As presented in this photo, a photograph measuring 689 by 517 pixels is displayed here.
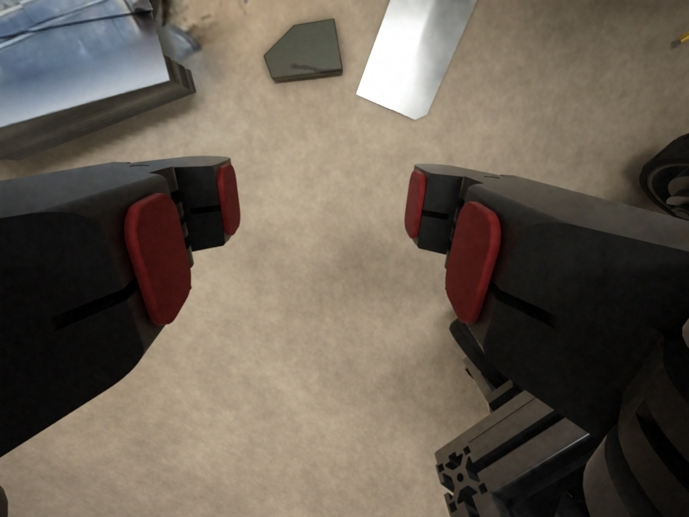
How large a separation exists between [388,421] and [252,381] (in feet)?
0.92

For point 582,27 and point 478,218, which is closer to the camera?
point 478,218

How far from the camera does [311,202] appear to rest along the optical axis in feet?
1.34

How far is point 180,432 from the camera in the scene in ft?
1.83

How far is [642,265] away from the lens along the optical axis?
1.79 inches

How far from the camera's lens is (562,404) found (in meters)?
0.06

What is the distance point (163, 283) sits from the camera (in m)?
0.07

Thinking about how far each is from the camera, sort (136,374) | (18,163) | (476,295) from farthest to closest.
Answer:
(136,374) → (18,163) → (476,295)

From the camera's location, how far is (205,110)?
37.0 centimetres

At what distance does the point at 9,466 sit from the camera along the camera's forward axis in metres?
0.59

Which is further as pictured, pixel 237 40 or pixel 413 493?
pixel 413 493

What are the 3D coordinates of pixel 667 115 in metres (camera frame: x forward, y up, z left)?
(0.367, 0.192, -0.434)

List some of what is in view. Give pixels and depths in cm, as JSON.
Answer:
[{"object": "thin flat plate", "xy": [408, 50], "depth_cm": 34.3}, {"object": "olive-green five-sided block", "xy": [310, 41], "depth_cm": 33.4}, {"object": "large metal panel", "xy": [49, 85], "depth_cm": 28.6}]

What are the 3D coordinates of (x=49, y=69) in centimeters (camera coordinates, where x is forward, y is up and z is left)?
(28.3, 19.7, 30.6)

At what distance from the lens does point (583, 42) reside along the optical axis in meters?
0.34

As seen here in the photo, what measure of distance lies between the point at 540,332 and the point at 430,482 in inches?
28.82

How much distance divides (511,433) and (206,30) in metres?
0.54

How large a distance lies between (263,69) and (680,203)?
21.36 inches
